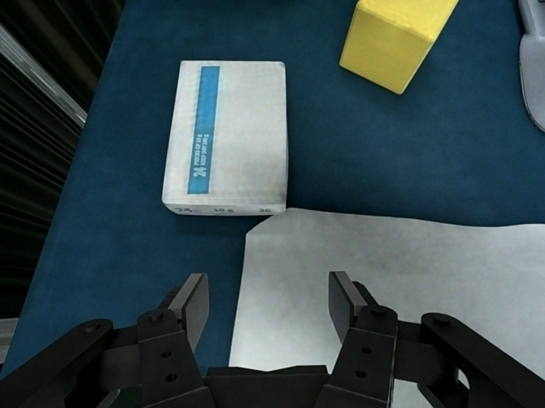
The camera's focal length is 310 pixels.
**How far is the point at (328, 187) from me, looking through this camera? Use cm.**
Around 28.4 centimeters.

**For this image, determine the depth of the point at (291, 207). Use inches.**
10.8 inches, roughly.

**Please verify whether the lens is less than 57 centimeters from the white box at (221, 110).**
yes

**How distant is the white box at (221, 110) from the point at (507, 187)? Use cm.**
I get 26.9 centimeters.

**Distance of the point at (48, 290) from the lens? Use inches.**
The point at (48, 290) sits about 10.1 inches away.

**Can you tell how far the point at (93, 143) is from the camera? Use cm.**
Maybe 29.6 centimeters.

